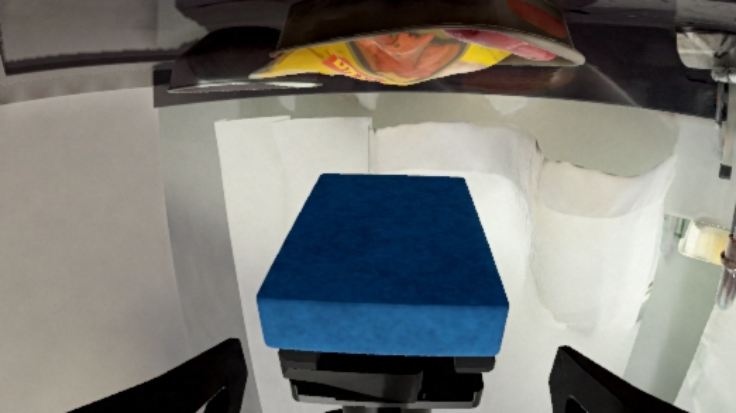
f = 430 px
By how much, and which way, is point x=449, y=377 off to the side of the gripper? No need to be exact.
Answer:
3 cm to the right
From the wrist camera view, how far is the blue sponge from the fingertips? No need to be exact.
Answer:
2 cm
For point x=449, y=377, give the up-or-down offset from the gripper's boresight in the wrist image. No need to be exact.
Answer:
9 cm down
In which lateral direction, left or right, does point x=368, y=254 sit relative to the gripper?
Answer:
left
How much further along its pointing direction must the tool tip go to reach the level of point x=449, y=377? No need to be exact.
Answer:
8 cm
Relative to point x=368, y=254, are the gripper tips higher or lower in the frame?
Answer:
lower
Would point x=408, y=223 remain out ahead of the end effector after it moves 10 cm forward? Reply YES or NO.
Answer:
NO
